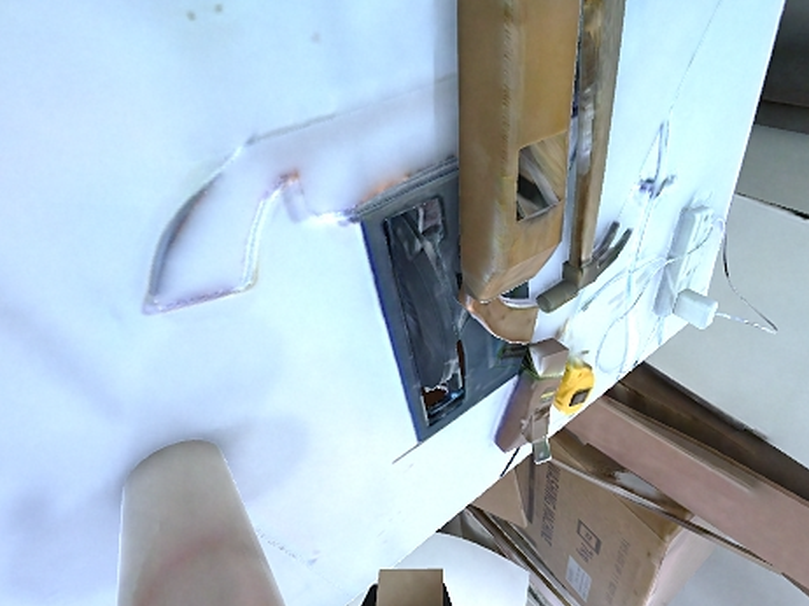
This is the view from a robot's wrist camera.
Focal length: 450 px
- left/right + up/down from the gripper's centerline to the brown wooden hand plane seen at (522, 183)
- Right 0.063 m, up 0.065 m
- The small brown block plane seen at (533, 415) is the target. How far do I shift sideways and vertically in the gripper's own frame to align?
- Right 0.108 m, down 0.170 m
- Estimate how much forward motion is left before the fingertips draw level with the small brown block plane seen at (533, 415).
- 0.380 m
